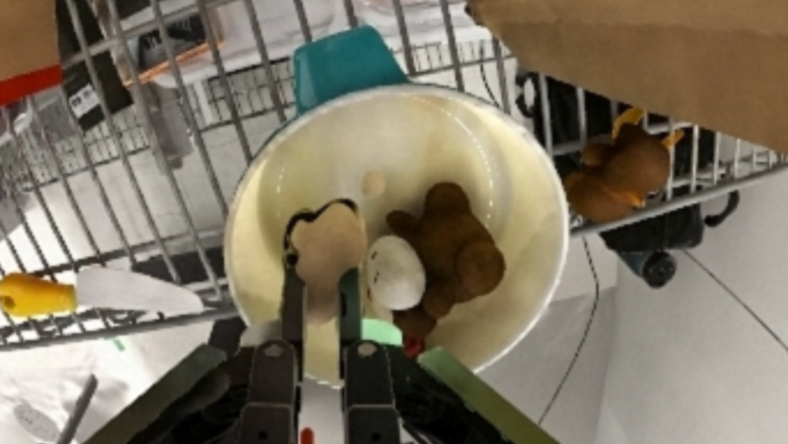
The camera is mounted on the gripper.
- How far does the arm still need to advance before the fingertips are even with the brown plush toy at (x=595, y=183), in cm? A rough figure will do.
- Close to 4 cm.
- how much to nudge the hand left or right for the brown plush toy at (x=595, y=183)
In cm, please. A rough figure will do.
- From here, 12 cm to the right.
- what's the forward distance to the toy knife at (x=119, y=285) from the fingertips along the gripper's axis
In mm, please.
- It's 45 mm.
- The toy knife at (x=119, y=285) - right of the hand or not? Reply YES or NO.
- NO
